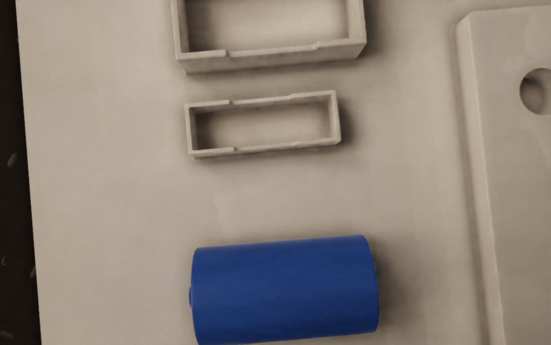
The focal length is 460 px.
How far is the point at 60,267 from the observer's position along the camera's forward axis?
6.79 inches

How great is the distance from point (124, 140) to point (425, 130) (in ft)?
0.378

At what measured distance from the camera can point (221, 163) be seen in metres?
0.175

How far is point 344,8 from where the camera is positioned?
7.01 inches

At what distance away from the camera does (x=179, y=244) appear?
17.4 centimetres

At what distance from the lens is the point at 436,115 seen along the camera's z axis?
177 millimetres

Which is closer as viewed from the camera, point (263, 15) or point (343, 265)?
point (343, 265)

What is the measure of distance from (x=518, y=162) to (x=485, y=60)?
0.038 meters

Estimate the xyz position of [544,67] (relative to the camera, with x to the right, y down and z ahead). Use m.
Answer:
(0.097, -0.038, 0.165)

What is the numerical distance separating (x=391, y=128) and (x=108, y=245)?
11.6 cm

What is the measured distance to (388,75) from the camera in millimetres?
178

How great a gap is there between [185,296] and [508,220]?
0.395 feet

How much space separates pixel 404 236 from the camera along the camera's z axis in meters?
0.175

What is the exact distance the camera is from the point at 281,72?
177 millimetres

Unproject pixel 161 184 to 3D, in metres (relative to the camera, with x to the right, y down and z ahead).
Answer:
(-0.043, 0.005, 0.174)

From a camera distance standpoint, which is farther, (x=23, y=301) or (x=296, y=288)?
(x=23, y=301)
